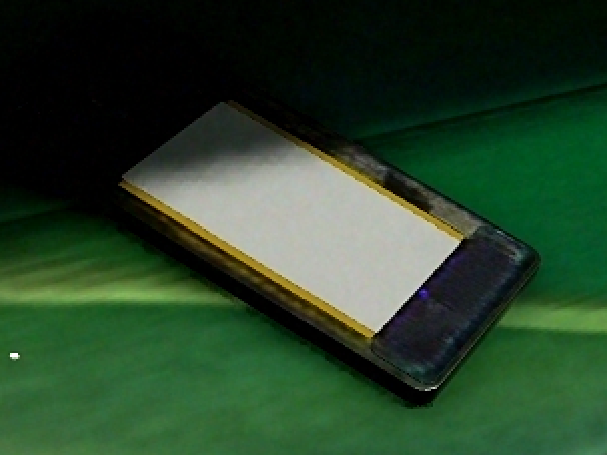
### Under 9 in from the camera, the black phone at column 387, row 301?
1. Yes
2. No
2. No

### How much is the distance from the black phone at column 387, row 301 to the spot at pixel column 515, row 163?
1. 6.0 in
2. 3.9 in
2. 3.9 in

### Next: the spot at pixel column 55, row 87 or the spot at pixel column 237, row 407, which is closer to the camera?
1. the spot at pixel column 55, row 87
2. the spot at pixel column 237, row 407
2. the spot at pixel column 237, row 407

### Measure the spot at pixel column 237, row 407 to the spot at pixel column 237, row 129, straight line.
1. 2.7 in
2. 4.1 in
3. 6.3 in
4. 9.8 in
2. 4.1 in

### The spot at pixel column 483, row 265 is how far from the camera?
1. 9.2 in
2. 17.3 in
2. 17.3 in

